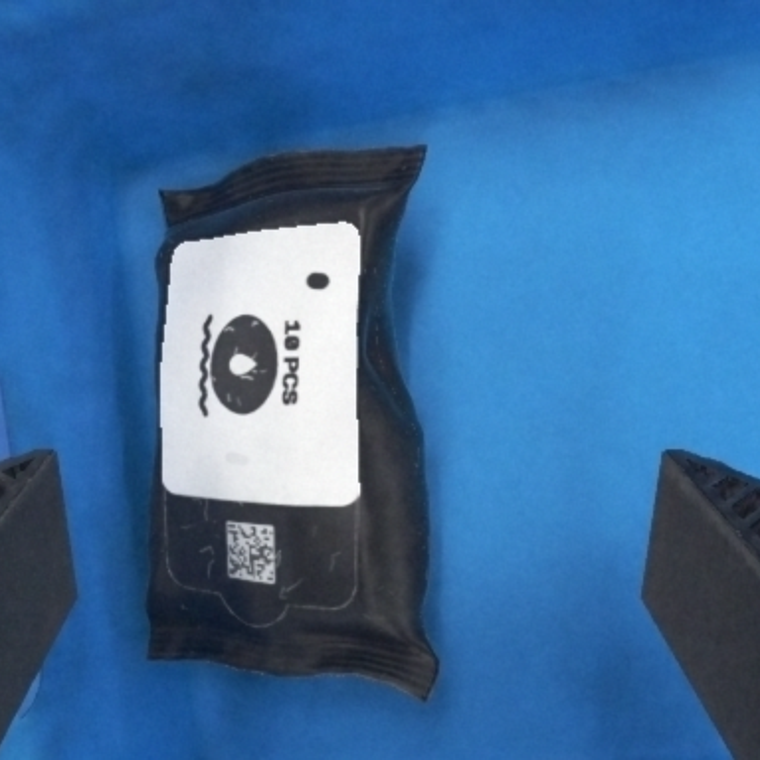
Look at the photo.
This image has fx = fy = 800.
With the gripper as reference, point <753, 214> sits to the right.
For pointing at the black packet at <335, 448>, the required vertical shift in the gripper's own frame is down.
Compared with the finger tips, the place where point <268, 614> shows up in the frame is lower.
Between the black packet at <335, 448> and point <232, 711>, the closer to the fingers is the black packet at <335, 448>.
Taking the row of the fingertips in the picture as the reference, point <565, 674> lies below it.
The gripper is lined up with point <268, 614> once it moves 2.1 cm left and 5.5 cm down.
